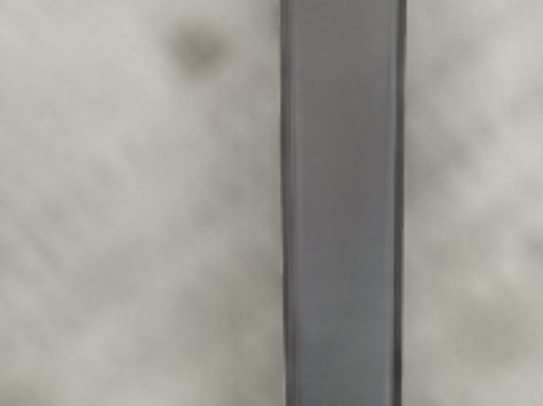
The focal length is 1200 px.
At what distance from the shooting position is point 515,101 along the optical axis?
125mm

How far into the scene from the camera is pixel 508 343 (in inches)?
5.22

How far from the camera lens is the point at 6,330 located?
0.130 metres

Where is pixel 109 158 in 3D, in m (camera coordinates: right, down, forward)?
(-0.017, -0.005, 0.125)

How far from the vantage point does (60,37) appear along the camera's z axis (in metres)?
0.121

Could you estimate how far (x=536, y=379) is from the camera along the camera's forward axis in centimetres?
13.4

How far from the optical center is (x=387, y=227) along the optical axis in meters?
0.099

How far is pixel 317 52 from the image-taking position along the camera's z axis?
0.095 m

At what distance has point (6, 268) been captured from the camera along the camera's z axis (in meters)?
0.128

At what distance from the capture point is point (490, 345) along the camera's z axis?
0.435ft
